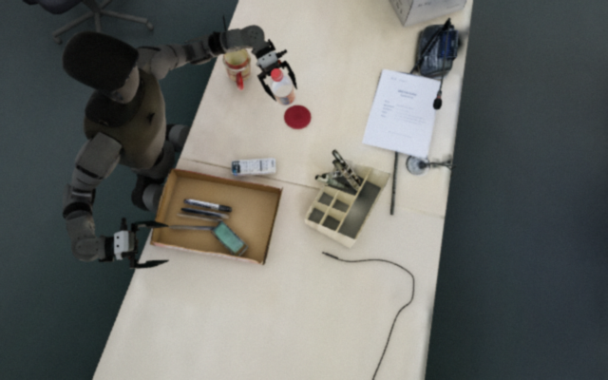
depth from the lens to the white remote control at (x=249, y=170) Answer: 1191 millimetres
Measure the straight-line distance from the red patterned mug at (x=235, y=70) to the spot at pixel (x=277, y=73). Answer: 302 millimetres
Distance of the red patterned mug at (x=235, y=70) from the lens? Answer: 1250 millimetres
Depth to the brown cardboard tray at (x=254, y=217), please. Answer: 1163 millimetres
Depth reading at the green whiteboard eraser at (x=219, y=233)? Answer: 1112 millimetres
